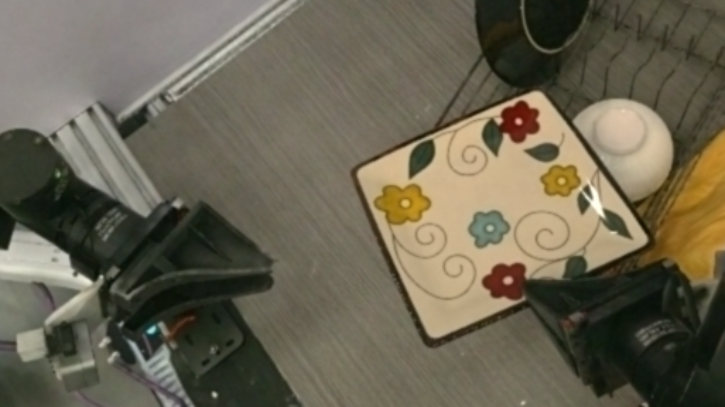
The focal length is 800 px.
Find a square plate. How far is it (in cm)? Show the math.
Location: (454, 253)
Edges: (386, 261), (602, 162)
Span in the image = √((602 - 386)² + (261 - 162)²) = 238 px
True span ≈ 21.4 cm
Distance = focal length · true span / span in the image = 800 · 21.4 / 238 = 71.9 cm
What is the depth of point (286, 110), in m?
1.053
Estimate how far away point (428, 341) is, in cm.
65.7
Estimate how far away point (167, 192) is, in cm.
104.0
